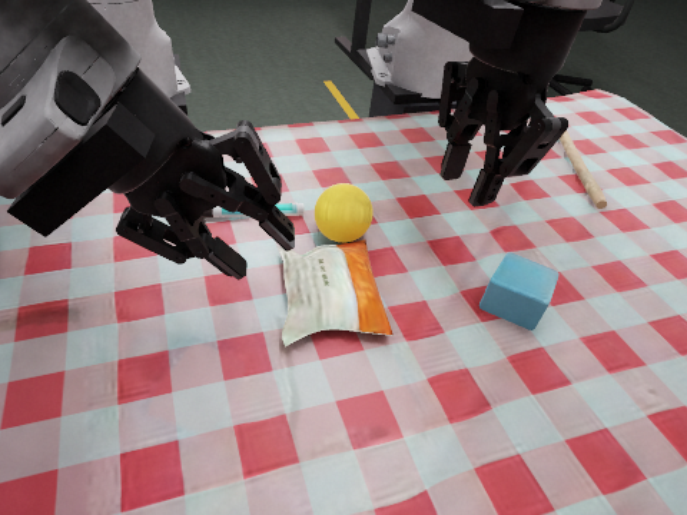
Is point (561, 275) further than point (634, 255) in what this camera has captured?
No

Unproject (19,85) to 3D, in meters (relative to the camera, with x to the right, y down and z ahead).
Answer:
(-0.175, -0.093, 0.253)

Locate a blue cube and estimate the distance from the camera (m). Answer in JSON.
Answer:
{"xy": [518, 282], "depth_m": 0.453}

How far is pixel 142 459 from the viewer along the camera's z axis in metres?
0.33

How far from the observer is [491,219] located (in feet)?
1.94

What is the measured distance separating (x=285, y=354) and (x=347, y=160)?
1.075 feet

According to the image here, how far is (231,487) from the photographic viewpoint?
1.073ft

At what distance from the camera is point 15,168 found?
0.785 ft

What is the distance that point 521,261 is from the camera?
0.48 metres

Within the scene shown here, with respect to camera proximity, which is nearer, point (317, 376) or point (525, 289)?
point (317, 376)

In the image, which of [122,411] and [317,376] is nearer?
[122,411]

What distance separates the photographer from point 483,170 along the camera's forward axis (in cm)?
44.1

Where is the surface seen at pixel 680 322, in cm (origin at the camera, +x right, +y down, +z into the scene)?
(32.6, 6.3, 49.6)

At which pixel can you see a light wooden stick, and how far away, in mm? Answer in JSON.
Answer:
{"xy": [573, 156], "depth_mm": 705}

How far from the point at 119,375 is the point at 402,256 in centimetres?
29.7

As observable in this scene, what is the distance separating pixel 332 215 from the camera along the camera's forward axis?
492mm

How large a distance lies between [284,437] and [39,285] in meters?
0.27

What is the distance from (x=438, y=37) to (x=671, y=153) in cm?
39.2

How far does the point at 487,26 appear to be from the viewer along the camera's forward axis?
0.32m

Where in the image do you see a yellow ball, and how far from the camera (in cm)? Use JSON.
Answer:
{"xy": [342, 206], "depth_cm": 49.0}
